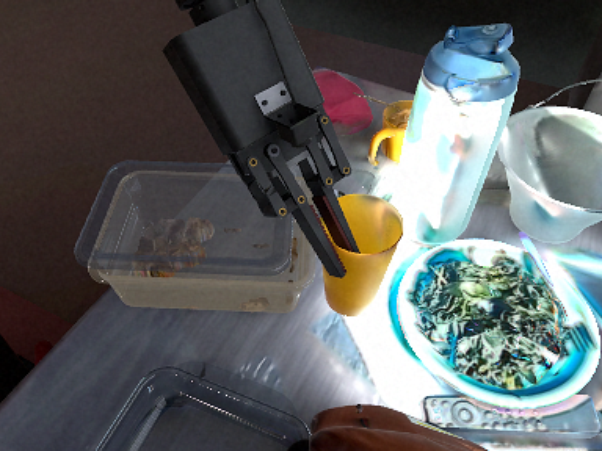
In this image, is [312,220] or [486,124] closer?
[312,220]

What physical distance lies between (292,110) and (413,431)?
0.995 feet

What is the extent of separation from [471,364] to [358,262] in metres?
0.239

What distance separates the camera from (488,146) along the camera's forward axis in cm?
60.9

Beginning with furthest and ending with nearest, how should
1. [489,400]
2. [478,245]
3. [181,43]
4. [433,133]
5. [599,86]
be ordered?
[599,86], [478,245], [433,133], [489,400], [181,43]

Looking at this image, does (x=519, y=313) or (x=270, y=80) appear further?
(x=519, y=313)

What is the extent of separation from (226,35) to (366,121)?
0.537 m

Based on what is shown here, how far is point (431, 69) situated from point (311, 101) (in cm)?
20.9

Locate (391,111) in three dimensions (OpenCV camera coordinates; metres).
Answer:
(0.146, -0.184, 0.850)

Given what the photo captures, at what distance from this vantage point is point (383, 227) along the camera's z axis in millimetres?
507

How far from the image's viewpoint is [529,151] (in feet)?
2.510

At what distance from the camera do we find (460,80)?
0.547 m

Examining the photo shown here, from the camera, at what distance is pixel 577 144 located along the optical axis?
75.7 cm

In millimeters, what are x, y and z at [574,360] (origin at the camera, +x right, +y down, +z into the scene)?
(314, 156, 603)

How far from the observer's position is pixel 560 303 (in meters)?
0.661

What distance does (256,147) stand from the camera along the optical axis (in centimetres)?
41.7

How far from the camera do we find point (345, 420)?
1.660 feet
